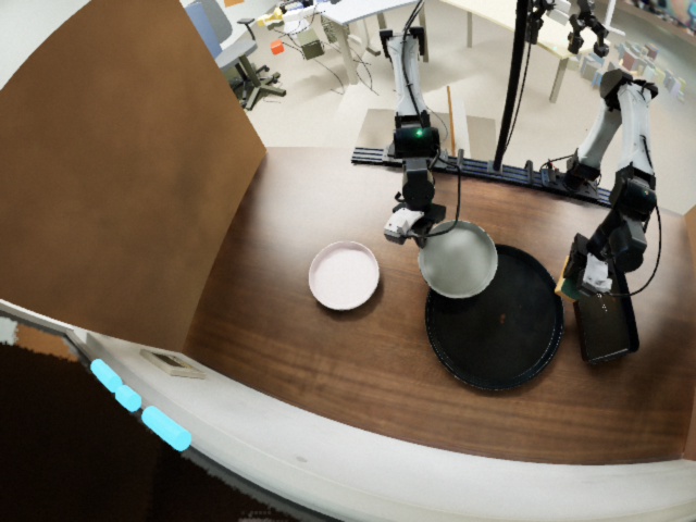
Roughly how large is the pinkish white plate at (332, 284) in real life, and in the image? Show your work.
Real size ≈ 18.3 cm
Opposite edges: (308, 275), (378, 275)
Size in pixels = 378 − 308 = 70 px
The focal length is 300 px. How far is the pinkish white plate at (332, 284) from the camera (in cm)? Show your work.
Distance from the camera = focal length × real size ÷ size in pixels = 300 × 18.3 ÷ 70 = 78.4 cm
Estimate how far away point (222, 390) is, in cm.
57.7
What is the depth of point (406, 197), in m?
0.507
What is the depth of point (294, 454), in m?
0.355
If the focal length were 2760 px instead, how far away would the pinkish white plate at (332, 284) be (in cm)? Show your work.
Distance from the camera = focal length × real size ÷ size in pixels = 2760 × 18.3 ÷ 70 = 721.5 cm
